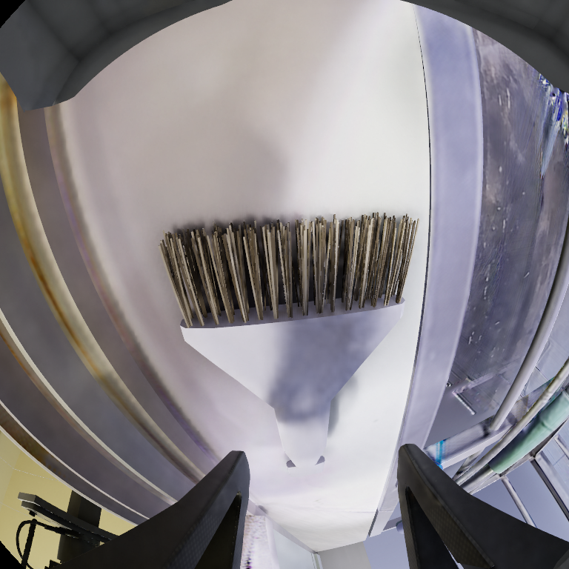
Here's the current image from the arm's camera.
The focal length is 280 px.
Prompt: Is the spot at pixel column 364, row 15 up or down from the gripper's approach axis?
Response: up

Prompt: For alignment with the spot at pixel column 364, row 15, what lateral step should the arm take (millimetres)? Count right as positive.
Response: 11

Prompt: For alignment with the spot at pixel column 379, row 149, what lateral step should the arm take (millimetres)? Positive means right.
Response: 16

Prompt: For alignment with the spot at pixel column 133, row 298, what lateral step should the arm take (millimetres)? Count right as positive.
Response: -64

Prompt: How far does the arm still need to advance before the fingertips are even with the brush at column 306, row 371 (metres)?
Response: 0.017

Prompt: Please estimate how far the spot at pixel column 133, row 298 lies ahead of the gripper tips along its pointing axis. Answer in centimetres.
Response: 1.2

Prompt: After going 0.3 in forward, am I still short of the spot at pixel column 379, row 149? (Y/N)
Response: Y

